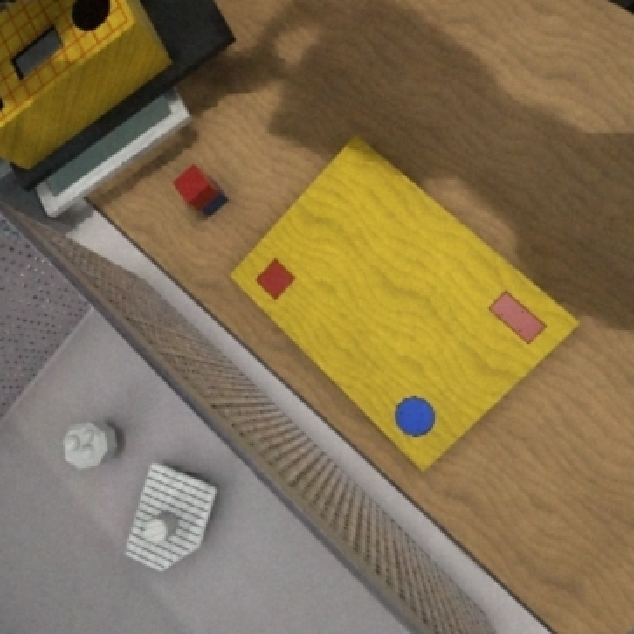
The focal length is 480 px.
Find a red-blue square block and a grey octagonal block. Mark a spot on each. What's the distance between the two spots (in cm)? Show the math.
Red-blue square block: pixel (201, 187), depth ~ 27.9 cm
Grey octagonal block: pixel (102, 446), depth ~ 28.5 cm
Gap across the image ~ 16.2 cm
Depth gap = 28.5 - 27.9 = 0.6 cm
Distance = sqrt(gap across the image**2 + depth gap**2) = sqrt(16.2**2 + 0.6**2) = 16.2 cm
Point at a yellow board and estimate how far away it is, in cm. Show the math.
Pixel: (353, 234)
Edge pixels: (300, 195), (501, 396)
Apparent size = sqrt((501 - 300)**2 + (396 - 195)**2) = 284 px
Actual size ~ 15.6 cm
Distance = focal length * actual size / apparent size = 480 * 15.6 / 284 = 26.4 cm
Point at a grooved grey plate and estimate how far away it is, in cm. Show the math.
Pixel: (180, 503)
Edge pixels: (156, 569), (185, 473)
Apparent size = sqrt((185 - 156)**2 + (569 - 473)**2) = 100 px
Actual size ~ 5.8 cm
Distance = focal length * actual size / apparent size = 480 * 5.8 / 100 = 27.8 cm
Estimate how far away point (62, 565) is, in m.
0.316
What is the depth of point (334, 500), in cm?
20.6
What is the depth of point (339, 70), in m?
0.295
